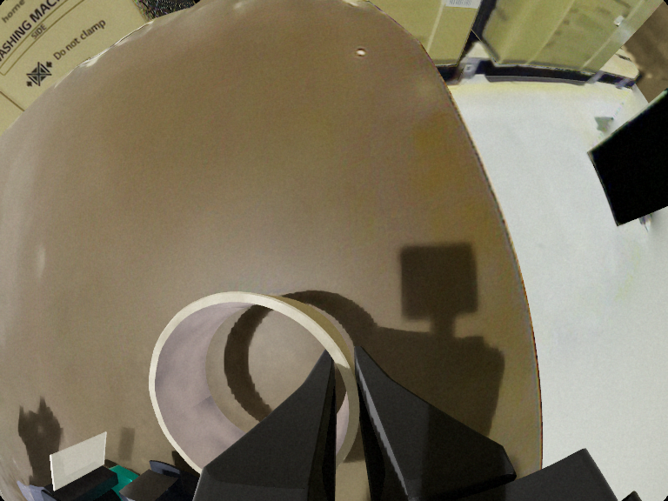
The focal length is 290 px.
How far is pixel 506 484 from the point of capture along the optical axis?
0.027 m

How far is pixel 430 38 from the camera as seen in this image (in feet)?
2.380

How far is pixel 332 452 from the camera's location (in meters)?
0.078

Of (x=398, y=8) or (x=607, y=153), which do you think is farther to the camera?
(x=607, y=153)

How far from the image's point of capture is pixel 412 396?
0.061 m

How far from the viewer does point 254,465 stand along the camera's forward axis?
37 mm

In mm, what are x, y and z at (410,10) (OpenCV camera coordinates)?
(223, -705, 607)

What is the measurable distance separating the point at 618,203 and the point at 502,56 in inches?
35.03

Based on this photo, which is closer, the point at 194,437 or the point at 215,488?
the point at 215,488

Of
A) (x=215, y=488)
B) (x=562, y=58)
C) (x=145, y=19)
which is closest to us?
(x=215, y=488)

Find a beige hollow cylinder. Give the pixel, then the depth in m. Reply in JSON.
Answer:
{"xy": [173, 376], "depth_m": 0.104}

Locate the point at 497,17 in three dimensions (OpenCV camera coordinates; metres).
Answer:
(0.647, -0.923, 0.732)

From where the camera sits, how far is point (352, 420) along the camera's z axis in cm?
8.7

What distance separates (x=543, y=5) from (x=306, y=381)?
1233 mm

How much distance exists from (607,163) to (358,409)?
1.599 meters

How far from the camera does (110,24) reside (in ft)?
1.221

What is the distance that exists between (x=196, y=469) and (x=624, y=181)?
1.627 meters

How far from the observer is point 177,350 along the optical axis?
0.349 ft
